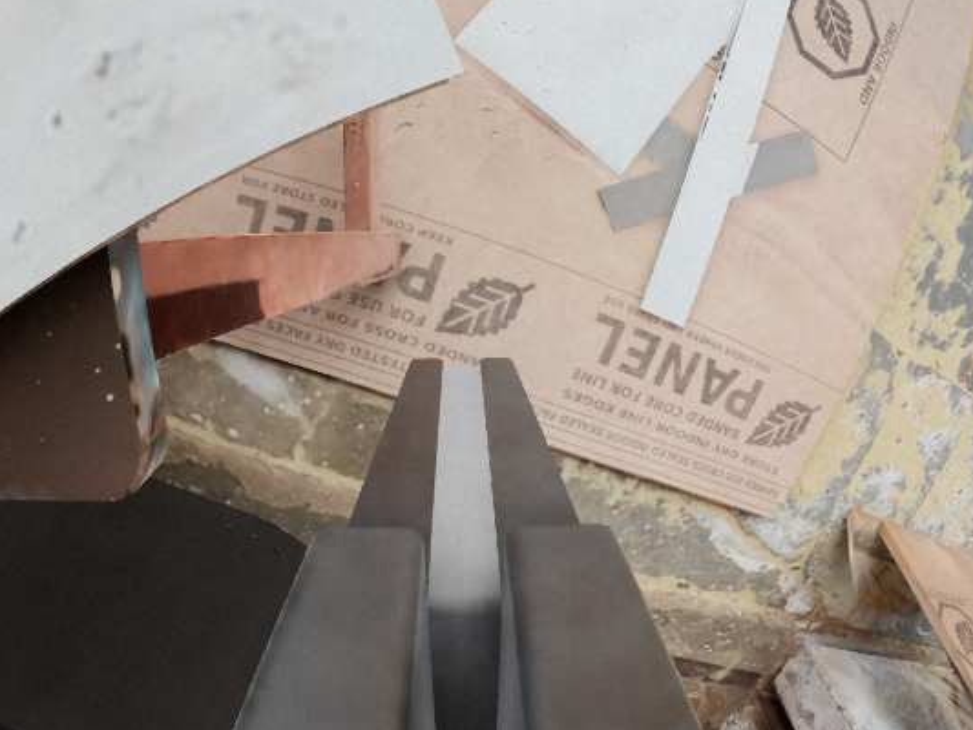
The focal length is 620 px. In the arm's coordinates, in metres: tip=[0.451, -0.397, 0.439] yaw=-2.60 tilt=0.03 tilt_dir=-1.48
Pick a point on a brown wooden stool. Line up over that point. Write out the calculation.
Brown wooden stool: pixel (73, 427)
Spot straight below the gripper: (452, 210)
Error right in the image ≈ -0.076 m
Error up in the image ≈ -0.006 m
Image right, in the arm's axes = (cos(yaw), sin(yaw)) = (cos(-2.60), sin(-2.60)) = (-0.857, -0.516)
Image up, in the arm's axes = (-sin(yaw), cos(yaw)) = (0.516, -0.857)
Move = error right × image right + error up × image up = -0.076 × (-0.857, -0.516) + (-0.006) × (0.516, -0.857) = (0.062, 0.044) m
New position = tip + move = (0.451, -0.397) + (0.062, 0.044) = (0.513, -0.353) m
Length of the move = √(0.062² + 0.044²) = 0.076 m
Lined up before the move (within 0.02 m)? 0.076 ≥ 0.02, so no
